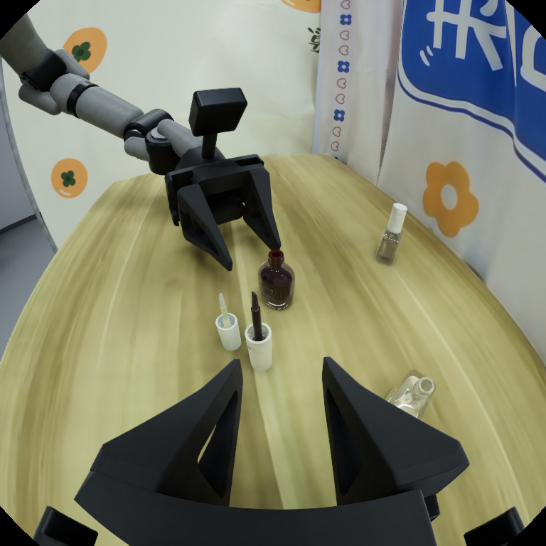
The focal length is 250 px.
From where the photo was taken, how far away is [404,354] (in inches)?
6.98

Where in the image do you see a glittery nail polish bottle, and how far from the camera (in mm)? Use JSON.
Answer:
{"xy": [389, 239], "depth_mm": 243}

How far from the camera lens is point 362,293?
0.230 meters

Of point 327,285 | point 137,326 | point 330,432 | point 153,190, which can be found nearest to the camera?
point 330,432

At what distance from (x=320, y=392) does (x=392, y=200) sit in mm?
370

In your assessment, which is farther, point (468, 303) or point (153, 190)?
point (153, 190)

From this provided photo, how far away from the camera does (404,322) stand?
0.662 ft

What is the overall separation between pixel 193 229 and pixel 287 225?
5.38 inches

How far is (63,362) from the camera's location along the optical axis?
0.539 ft

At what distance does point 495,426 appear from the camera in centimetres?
11.3

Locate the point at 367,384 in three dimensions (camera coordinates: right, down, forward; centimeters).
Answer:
(7.0, 8.3, 16.1)

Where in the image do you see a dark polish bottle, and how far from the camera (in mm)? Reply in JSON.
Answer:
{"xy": [281, 285], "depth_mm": 195}

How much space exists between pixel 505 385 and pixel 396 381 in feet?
0.397

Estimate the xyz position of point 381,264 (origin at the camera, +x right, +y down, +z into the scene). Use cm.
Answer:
(12.4, -1.0, 26.4)

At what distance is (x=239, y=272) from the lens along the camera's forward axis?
257 mm

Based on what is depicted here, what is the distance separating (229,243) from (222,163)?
10.4cm

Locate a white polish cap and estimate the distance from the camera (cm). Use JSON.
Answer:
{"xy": [396, 215], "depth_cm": 23.1}

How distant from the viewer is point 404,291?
9.07 inches

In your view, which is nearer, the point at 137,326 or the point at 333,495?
the point at 333,495

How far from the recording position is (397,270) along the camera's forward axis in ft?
0.837
